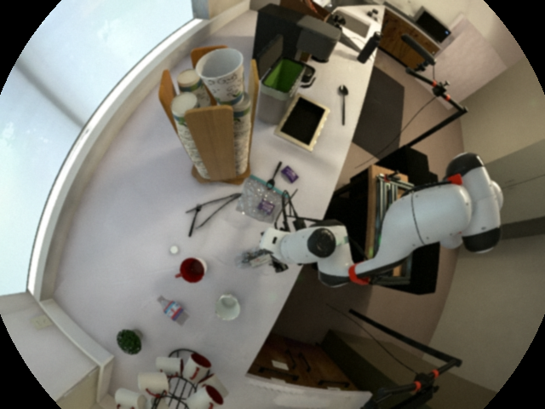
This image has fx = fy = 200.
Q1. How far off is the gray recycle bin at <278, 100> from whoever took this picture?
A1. 692 millimeters

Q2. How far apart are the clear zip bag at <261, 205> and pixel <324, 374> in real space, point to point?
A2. 1123 millimeters

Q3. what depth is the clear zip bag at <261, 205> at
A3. 760 millimeters

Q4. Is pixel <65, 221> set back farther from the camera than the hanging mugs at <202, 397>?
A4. yes

